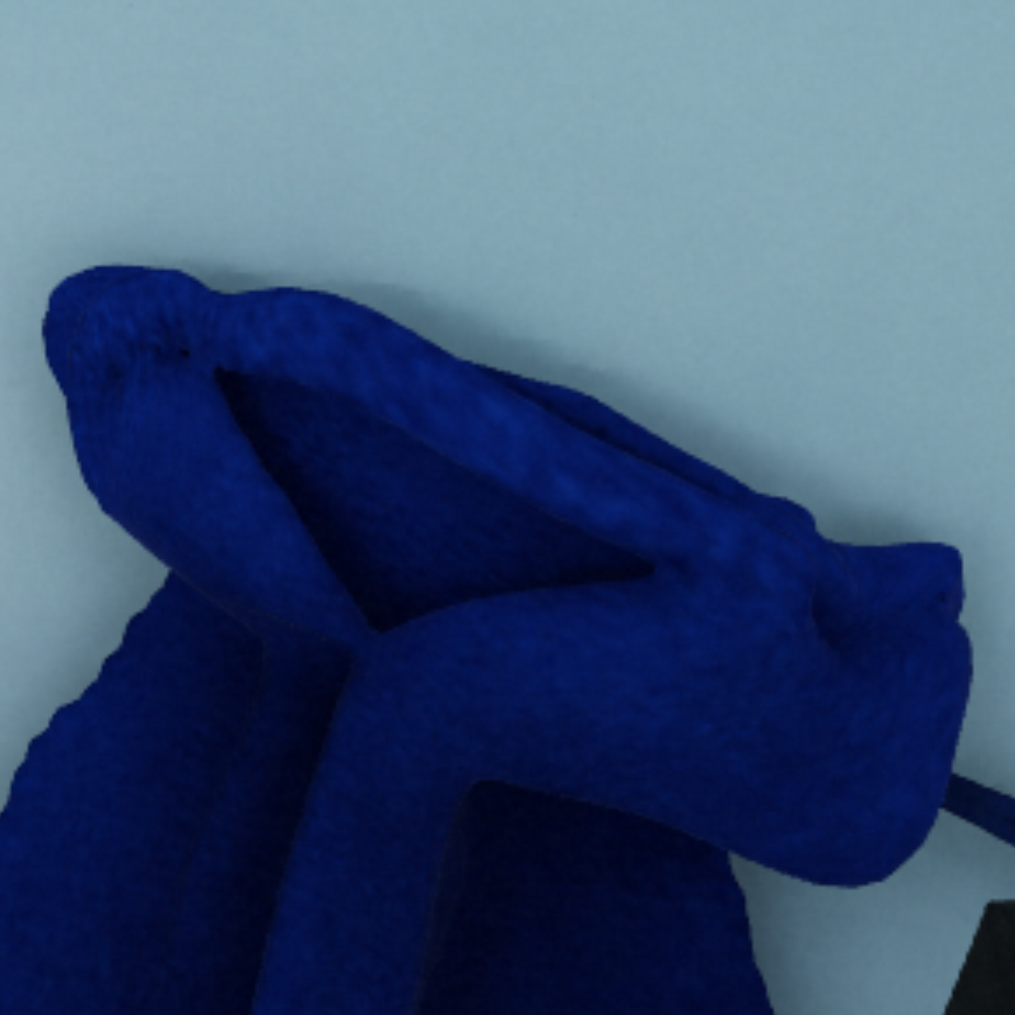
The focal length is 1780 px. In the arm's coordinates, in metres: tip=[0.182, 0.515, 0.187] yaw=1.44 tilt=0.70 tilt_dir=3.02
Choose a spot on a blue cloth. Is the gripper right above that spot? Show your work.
Blue cloth: at (320, 796)
Spot straight below the gripper: (316, 696)
Error right in the picture ≈ 0.000 m
Error up in the picture ≈ -0.009 m
Picture right, in the arm's axes = (cos(yaw), sin(yaw)) = (cos(1.44), sin(1.44)) = (0.130, 0.991)
Picture up, in the arm's axes = (-sin(yaw), cos(yaw)) = (-0.991, 0.130)
Move = error right × picture right + error up × picture up = 0.000 × (0.130, 0.991) + (-0.009) × (-0.991, 0.130) = (0.009, -0.001) m
Target = tip + move = (0.182, 0.515) + (0.009, -0.001) = (0.191, 0.514) m
Distance to move = √(0.009² + (-0.001)²) = 0.009 m
Lined up (within 0.02 m)? 0.009 < 0.02, so yes
